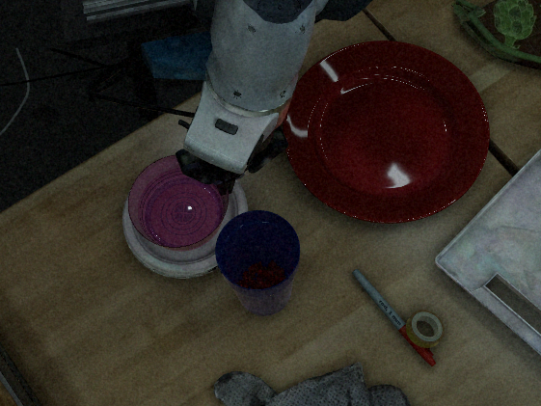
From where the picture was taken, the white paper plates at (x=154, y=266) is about 97.4 cm away.
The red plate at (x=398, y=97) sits 107.2 cm from the camera.
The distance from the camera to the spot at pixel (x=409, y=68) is 107.4 cm.
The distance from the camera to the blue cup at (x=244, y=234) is 90.3 cm.
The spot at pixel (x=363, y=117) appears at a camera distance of 106.3 cm.
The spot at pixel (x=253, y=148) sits 76.3 cm from the camera.
